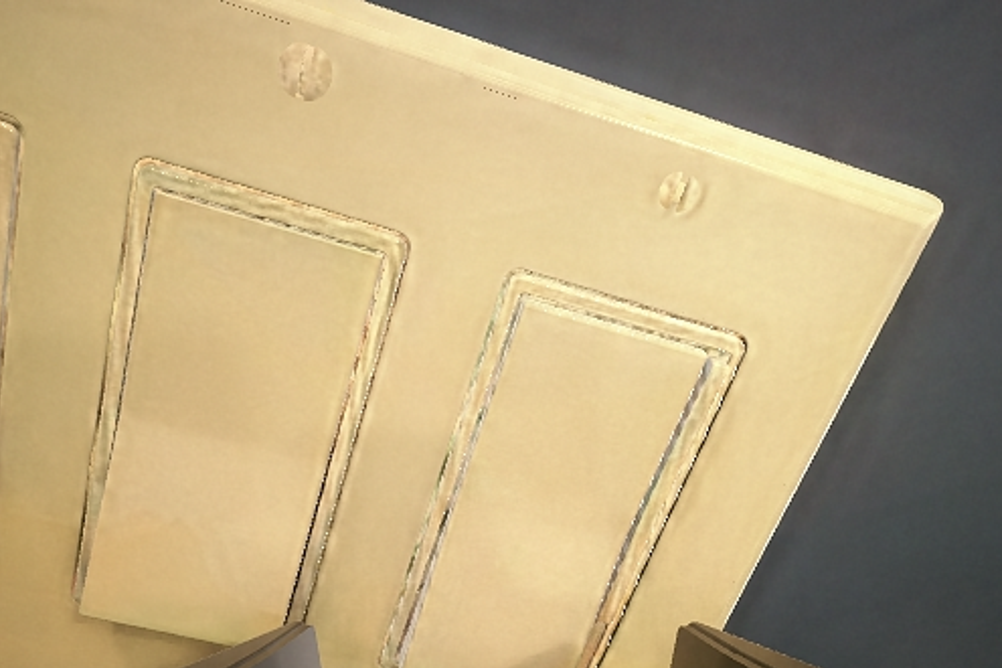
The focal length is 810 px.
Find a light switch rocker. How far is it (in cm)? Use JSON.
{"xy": [286, 296], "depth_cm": 10.0}
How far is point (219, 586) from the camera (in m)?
0.113
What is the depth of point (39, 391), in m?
0.106
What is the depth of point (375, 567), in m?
0.118
